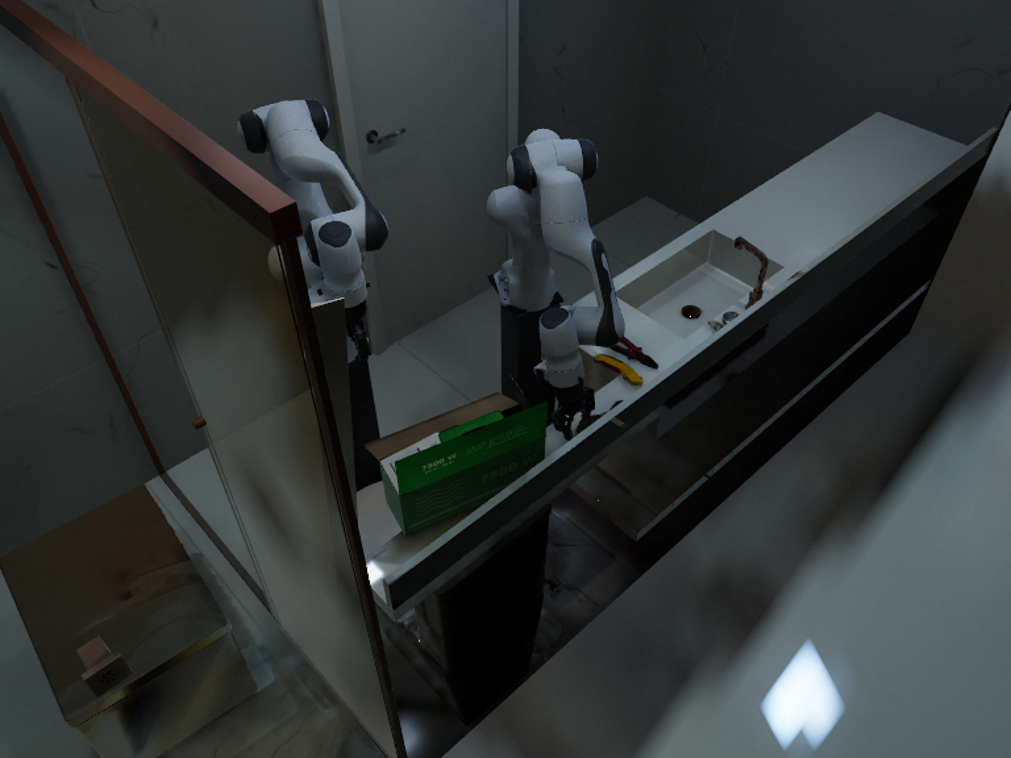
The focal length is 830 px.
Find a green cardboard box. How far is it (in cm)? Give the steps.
Position in the image: (477, 449)
Endpoints: (384, 493), (547, 412)
Size in pixels = √((547 - 384)² + (493 - 412)²) = 182 px
Physical size ≈ 42.2 cm
Depth = focal length × physical size / size in pixels = 830 × 42.2 / 182 = 192.5 cm
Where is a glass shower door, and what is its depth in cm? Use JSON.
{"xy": [257, 202], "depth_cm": 105.6}
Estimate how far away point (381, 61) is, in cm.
290.8
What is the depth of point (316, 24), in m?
2.685
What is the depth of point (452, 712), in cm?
256.3
